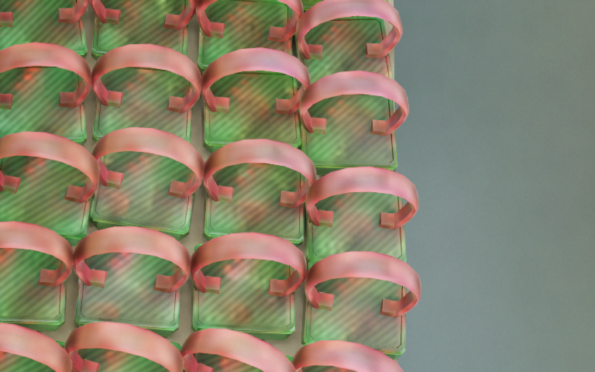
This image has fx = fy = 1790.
Work out how far the green square block at <113, 269> is from the camera's viewpoint. Answer in mm.
Answer: Depth: 778 mm.
Work out how far the spot at pixel <260, 241> is from the camera's viewpoint. Answer in mm.
Answer: Depth: 749 mm.
Work out how far the spot at pixel <431, 138> is from the camera's viewpoint. Answer in mm.
Answer: Depth: 994 mm.
Work out how far the spot at pixel <63, 105> is from the camera's viewpoint. Answer in mm.
Answer: Depth: 817 mm.
